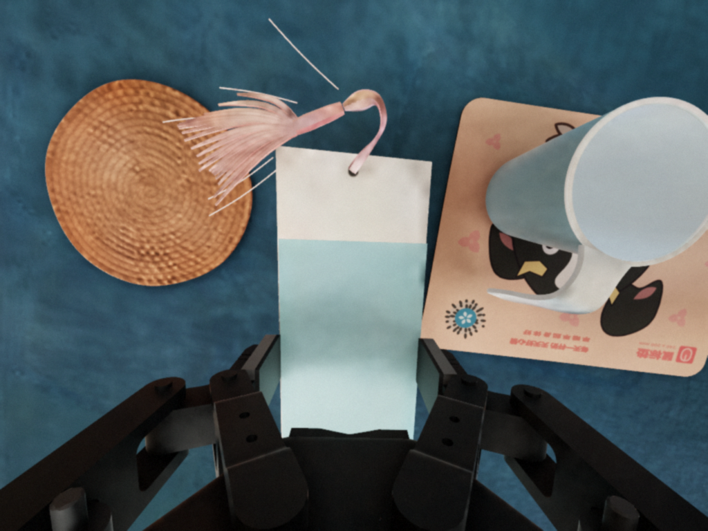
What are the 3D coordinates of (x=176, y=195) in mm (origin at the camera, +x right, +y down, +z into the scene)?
(-136, -54, 236)

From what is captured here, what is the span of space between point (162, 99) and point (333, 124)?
0.126 m

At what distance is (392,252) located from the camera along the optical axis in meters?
0.138

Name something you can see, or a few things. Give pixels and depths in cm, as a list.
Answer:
- light blue cup (626, 178): 18.8 cm

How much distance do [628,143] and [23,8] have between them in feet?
1.347

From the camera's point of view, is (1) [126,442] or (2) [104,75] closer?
(1) [126,442]

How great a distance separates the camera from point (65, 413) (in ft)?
0.884

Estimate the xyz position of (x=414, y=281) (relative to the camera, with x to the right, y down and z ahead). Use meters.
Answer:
(0.028, 0.007, 0.141)

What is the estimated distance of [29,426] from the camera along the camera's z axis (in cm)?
27.1

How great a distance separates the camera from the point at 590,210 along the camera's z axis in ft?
0.701

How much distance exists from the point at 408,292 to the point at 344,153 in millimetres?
68

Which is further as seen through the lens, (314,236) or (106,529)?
(314,236)

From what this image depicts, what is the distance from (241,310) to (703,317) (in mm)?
394

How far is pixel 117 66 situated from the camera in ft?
0.742

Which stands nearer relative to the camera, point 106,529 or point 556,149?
point 106,529

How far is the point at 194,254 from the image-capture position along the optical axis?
0.243 metres

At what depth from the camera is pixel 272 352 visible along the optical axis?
0.130 meters

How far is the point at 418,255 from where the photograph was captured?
139mm
